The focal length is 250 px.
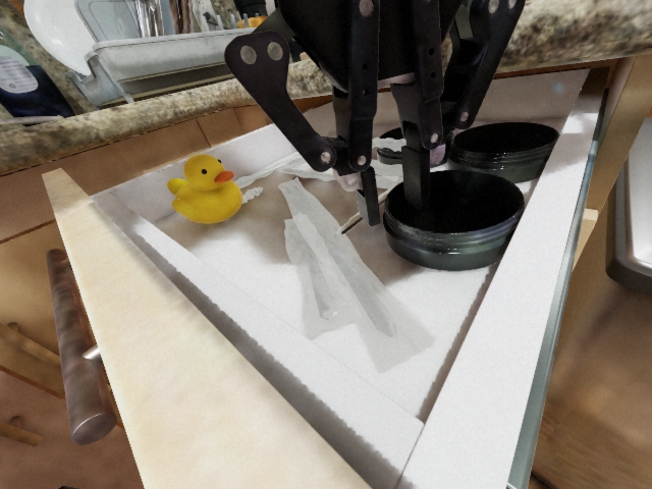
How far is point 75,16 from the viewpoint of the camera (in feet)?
2.10

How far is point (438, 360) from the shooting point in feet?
0.37

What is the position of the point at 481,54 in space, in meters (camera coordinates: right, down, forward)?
(0.077, -0.092, 0.113)

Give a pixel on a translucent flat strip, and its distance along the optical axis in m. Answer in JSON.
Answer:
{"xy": [334, 302], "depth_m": 0.150}

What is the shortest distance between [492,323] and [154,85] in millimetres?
752

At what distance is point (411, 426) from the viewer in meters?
0.05

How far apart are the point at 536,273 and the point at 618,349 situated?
1.089ft

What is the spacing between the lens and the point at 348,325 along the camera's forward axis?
142 mm

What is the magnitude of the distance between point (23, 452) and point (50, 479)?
80mm

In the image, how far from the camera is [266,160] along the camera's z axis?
1.401 ft

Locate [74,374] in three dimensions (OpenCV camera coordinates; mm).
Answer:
(-94, 50, 107)

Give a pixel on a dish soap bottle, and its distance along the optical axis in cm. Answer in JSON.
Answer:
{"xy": [15, 67], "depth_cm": 64.3}

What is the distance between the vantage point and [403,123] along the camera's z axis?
0.14 m

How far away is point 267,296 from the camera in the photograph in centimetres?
18.0

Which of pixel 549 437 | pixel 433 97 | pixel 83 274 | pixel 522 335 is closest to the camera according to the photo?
pixel 522 335

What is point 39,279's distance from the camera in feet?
1.31

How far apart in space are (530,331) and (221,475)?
7.5cm

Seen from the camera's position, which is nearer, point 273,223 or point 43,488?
point 273,223

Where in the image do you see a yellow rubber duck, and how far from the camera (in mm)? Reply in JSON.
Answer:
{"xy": [205, 197], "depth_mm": 271}

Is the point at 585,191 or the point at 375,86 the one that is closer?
the point at 375,86

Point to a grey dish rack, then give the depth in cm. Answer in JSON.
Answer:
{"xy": [113, 80], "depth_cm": 53.8}
